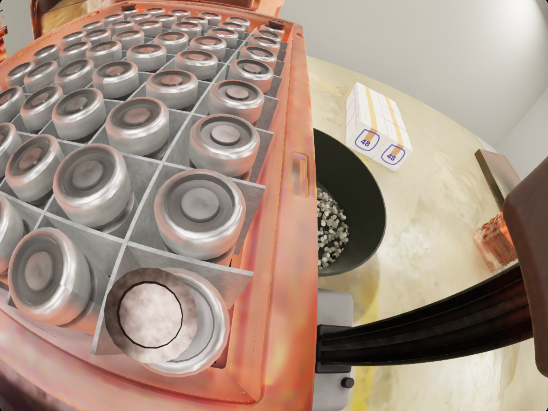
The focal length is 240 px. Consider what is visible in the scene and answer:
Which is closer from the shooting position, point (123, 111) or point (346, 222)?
point (123, 111)

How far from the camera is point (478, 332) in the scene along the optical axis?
7.84 inches

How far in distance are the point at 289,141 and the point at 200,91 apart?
9.2cm

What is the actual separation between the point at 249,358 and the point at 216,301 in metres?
0.025

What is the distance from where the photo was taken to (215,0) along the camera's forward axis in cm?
28.2

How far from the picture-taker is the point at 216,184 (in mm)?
86

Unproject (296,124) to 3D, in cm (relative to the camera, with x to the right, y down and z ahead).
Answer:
(1.1, -3.9, 10.8)

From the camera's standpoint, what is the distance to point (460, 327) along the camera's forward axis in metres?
0.225

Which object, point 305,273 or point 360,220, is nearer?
point 305,273

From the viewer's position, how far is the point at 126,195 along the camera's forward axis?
0.080 metres

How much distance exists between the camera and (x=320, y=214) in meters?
1.138

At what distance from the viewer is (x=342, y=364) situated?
481mm

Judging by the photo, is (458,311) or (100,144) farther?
(458,311)

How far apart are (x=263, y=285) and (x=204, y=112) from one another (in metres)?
0.122

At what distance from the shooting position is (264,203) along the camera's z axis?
0.367 ft

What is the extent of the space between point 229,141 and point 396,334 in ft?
1.487

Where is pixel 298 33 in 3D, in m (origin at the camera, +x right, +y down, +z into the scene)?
(0.031, -0.211, 0.235)
